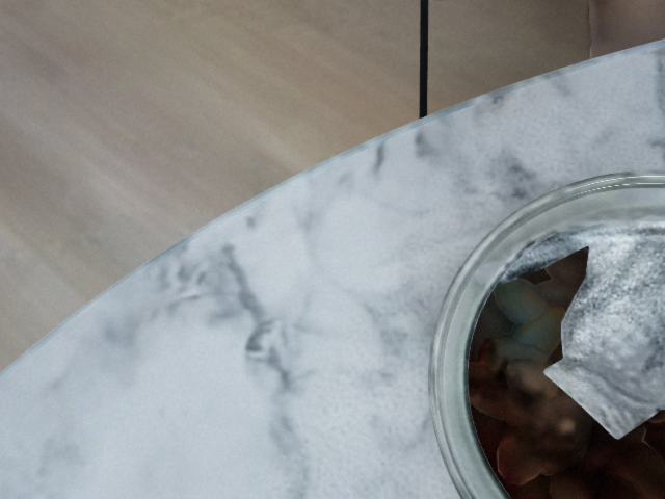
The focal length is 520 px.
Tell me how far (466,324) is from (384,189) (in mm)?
81

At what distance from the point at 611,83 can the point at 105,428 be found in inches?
8.19

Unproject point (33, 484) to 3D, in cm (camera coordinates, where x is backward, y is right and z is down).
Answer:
(-18.7, -10.7, 8.4)

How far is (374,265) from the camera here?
17.5cm

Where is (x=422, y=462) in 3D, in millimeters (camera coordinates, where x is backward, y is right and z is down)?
(-159, 27, 65)

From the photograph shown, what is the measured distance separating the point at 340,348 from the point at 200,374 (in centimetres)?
5.1

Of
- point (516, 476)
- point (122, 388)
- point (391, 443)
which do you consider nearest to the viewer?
point (516, 476)

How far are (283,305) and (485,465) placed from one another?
9.4 cm

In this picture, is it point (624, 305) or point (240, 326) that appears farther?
point (240, 326)

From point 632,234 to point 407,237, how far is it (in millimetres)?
77

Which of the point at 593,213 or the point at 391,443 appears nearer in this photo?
the point at 593,213

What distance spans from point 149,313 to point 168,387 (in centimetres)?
2.8

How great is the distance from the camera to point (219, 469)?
173 mm

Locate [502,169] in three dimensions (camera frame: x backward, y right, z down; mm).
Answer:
(-172, 56, -26)

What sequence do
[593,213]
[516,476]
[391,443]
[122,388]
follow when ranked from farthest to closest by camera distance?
[122,388] → [391,443] → [516,476] → [593,213]

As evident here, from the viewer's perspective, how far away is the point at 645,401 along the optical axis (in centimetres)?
10.9

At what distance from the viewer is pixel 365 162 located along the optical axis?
7.24 inches

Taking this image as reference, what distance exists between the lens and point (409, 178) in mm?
179

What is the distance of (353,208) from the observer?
7.14 inches

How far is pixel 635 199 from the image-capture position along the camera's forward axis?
106 millimetres

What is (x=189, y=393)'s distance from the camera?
0.181 metres

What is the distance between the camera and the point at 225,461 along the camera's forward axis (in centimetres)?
17.3
